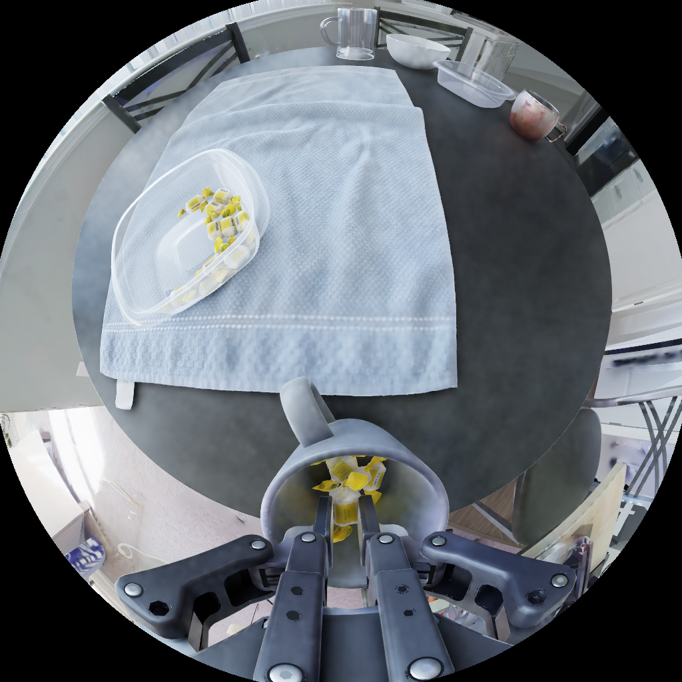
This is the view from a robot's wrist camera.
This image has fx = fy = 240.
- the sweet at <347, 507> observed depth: 10.1 cm
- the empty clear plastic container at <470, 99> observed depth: 25.8 cm
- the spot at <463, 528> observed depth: 84.0 cm
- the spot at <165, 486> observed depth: 84.9 cm
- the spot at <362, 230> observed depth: 21.1 cm
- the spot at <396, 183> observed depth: 22.4 cm
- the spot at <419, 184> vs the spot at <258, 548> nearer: the spot at <258, 548>
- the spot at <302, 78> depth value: 26.3 cm
